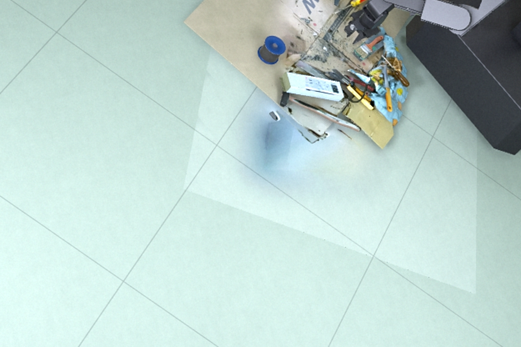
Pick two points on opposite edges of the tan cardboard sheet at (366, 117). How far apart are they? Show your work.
Actual span ≈ 18.9 cm
Edge pixels: (348, 102), (390, 138)
Span in the image = √((390 - 348)² + (138 - 102)²) = 55 px
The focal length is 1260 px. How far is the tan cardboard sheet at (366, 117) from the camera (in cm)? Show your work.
Depth = focal length · actual span / span in the image = 1260 · 18.9 / 55 = 433.0 cm
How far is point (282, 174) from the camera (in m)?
3.960
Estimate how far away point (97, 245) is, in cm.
350.8
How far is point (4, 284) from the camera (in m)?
3.314
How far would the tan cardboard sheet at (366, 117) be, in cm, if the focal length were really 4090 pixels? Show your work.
Depth = focal length · actual span / span in the image = 4090 · 18.9 / 55 = 1405.5 cm
